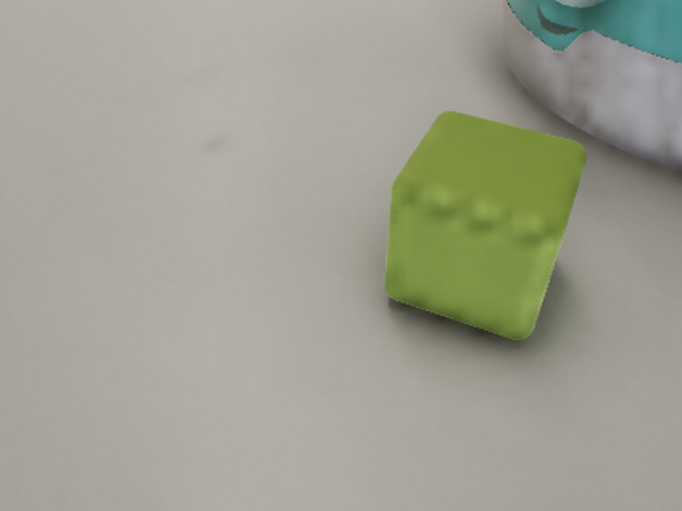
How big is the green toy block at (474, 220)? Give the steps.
Physical size: about 3.4 cm
Edges: (444, 315), (505, 124)
Size in the image = sqrt((505 - 444)^2 + (315 - 124)^2) = 201 px
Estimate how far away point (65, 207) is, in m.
0.132
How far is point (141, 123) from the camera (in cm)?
15.6
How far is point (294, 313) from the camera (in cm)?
11.2
